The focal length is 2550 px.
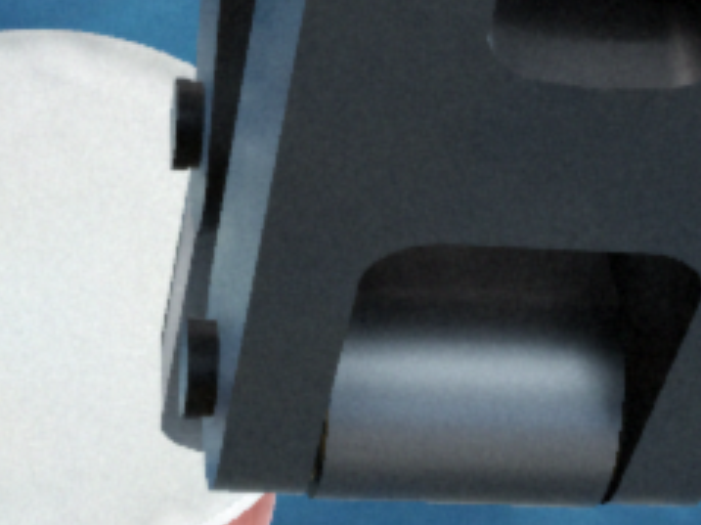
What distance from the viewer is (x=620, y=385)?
121mm

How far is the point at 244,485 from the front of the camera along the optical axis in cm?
12.2

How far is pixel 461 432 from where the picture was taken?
0.395ft

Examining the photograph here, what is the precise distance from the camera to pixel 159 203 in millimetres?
236

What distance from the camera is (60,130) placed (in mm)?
238

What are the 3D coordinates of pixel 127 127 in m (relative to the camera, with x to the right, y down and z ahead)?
(-0.021, -0.013, 0.239)

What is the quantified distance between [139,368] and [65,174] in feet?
0.068

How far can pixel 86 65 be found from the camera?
0.242m

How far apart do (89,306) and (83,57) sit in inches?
1.05

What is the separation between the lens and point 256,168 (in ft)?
0.355

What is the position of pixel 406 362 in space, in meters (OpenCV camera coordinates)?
(0.003, 0.005, 0.120)

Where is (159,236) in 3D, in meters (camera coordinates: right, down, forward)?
(-0.018, -0.002, 0.234)

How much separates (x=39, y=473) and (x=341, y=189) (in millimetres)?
123

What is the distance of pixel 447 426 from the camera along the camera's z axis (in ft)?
0.394

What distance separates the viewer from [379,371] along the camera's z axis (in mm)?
119
